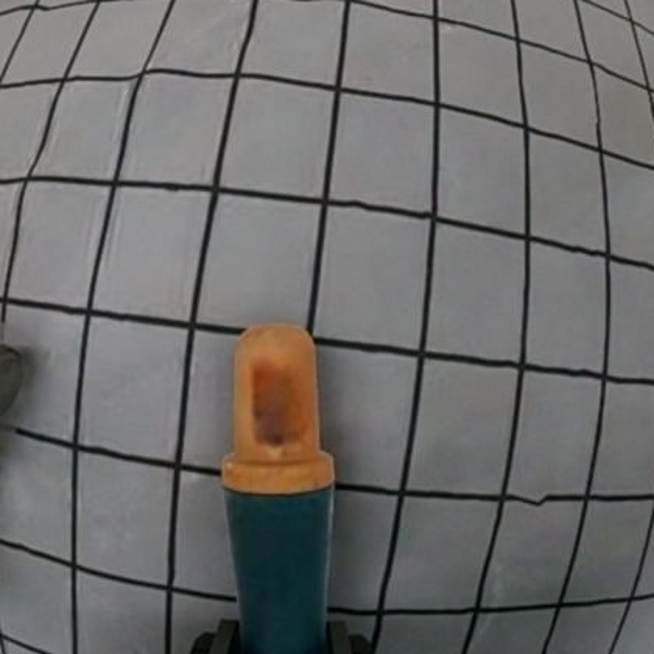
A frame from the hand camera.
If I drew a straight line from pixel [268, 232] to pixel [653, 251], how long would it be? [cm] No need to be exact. 16
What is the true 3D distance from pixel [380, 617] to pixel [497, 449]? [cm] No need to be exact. 7
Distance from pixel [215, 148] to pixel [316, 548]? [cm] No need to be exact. 13
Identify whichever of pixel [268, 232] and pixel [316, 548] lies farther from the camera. pixel [268, 232]
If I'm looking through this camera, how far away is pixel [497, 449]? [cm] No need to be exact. 15
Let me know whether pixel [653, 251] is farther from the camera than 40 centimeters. Nope.
